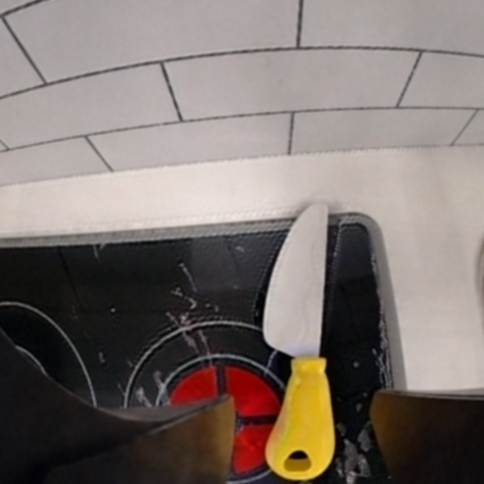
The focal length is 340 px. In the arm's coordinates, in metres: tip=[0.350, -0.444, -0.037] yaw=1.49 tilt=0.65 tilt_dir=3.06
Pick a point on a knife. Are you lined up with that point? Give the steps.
Knife: pixel (294, 271)
Spot straight below the gripper: (297, 393)
Gap right in the image ≈ 0.000 m
Gap up in the image ≈ 0.052 m
Image right, in the arm's axes = (cos(yaw), sin(yaw)) = (cos(1.49), sin(1.49)) = (0.081, 0.997)
Image up, in the arm's axes = (-sin(yaw), cos(yaw)) = (-0.997, 0.081)
Move = gap right · image right + gap up · image up = 0.000 · (0.081, 0.997) + 0.052 · (-0.997, 0.081) = (-0.052, 0.004) m
Goal = tip + move = (0.350, -0.444) + (-0.052, 0.004) = (0.298, -0.440) m
Length of the move = √((-0.052)² + 0.004²) = 0.052 m
Lined up (within 0.02 m)? 0.052 ≥ 0.02, so no
